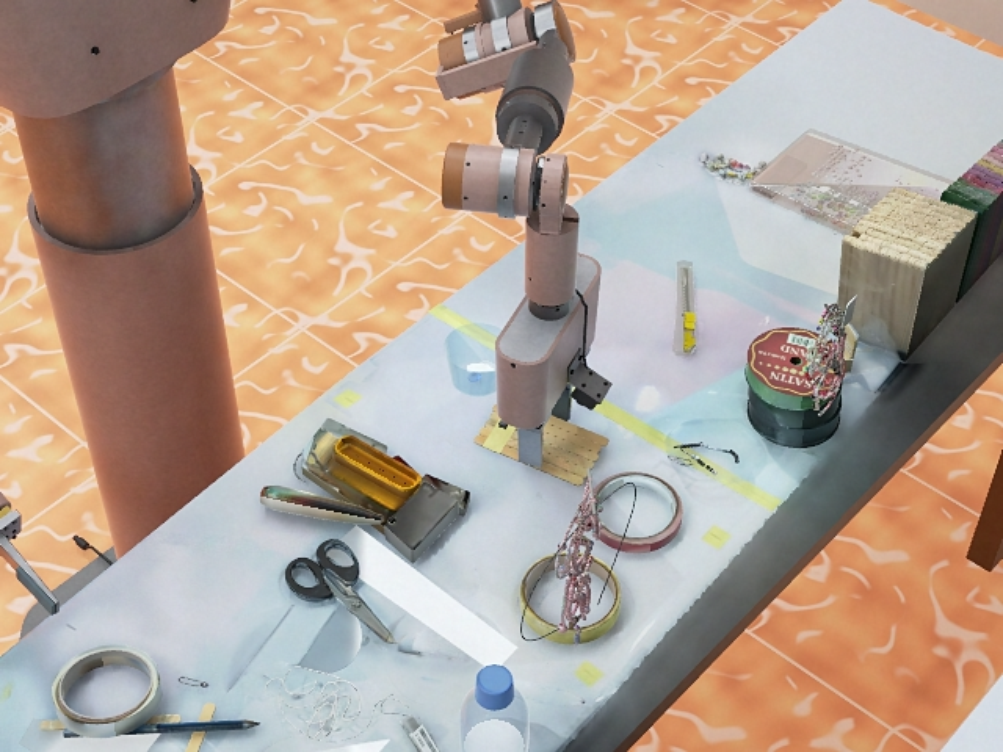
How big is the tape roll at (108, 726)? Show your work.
True span ≈ 8.5 cm
Opposite edges: (53, 702), (161, 680)
Span in pixels = √((161 − 53)² + (702 − 680)²) = 110 px
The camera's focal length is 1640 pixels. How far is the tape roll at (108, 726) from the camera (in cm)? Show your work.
Depth = focal length × true span / span in pixels = 1640 × 8.5 / 110 = 126.7 cm
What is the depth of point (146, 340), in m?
1.697
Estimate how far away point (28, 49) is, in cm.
136.7
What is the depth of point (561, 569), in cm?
115.9
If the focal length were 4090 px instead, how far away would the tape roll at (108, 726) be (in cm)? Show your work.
Depth = focal length × true span / span in pixels = 4090 × 8.5 / 110 = 316.0 cm
